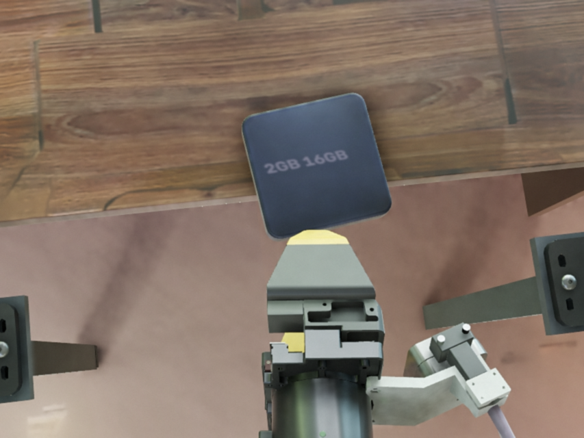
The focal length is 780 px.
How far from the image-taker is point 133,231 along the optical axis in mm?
1401

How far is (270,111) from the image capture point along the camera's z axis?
63.3cm

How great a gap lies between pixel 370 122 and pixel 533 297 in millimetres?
357

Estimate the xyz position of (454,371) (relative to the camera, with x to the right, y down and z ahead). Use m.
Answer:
(0.091, 0.085, 0.436)

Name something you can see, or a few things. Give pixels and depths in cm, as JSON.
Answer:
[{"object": "dark rounded square slab", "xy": [316, 140], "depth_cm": 63.1}]

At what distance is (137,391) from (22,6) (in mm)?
847

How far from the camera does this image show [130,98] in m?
0.649

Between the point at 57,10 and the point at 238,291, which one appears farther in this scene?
the point at 238,291

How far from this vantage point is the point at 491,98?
0.670 meters

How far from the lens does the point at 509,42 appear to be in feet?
2.230

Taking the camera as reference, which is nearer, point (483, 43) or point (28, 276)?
point (483, 43)

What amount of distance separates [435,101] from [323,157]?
11.6 cm

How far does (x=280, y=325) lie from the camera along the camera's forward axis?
0.435 metres

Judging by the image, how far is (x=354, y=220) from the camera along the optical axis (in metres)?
0.623

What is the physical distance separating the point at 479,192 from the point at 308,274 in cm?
107.7

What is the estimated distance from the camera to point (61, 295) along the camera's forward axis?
1374 millimetres

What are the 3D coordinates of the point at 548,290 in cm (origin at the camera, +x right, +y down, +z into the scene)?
(20.7, 5.8, 63.2)

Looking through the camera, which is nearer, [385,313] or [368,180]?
[368,180]
